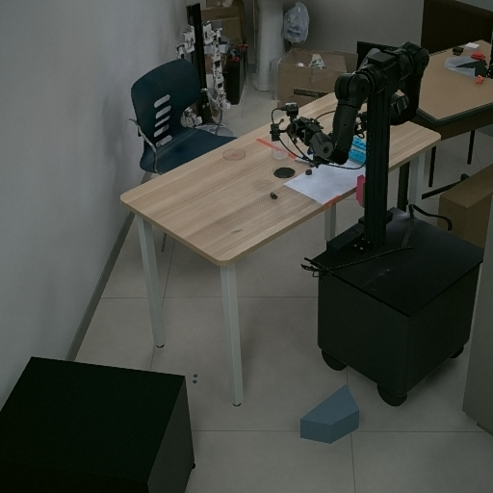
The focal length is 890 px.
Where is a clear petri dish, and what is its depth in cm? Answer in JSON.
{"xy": [236, 155], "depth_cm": 353.9}
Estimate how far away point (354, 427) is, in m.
3.323
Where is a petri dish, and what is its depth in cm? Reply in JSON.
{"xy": [281, 168], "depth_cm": 343.9}
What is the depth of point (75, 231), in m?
3.681
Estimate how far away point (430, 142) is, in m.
3.566
